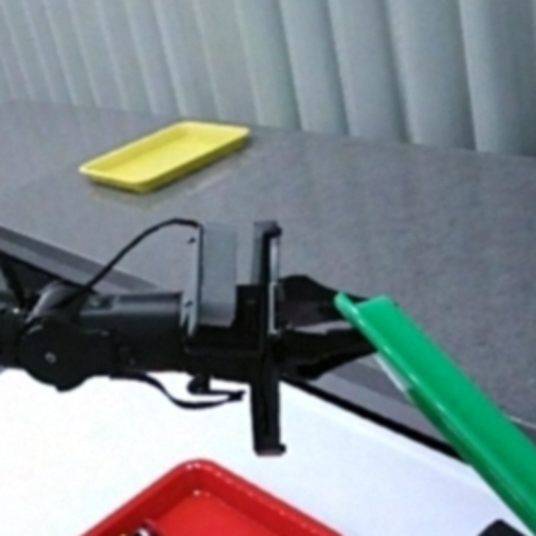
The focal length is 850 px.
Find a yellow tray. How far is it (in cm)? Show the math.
Position in the image: (185, 152)
Opposite edges: (104, 182), (232, 126)
Size in the image = √((232 − 104)² + (182 − 126)²) = 140 px
Actual size ≈ 31.4 cm
Depth = focal length × actual size ÷ size in the image = 850 × 31.4 ÷ 140 = 190.6 cm
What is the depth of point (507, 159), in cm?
141.9
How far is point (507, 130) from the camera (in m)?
1.464
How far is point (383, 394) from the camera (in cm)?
97.1
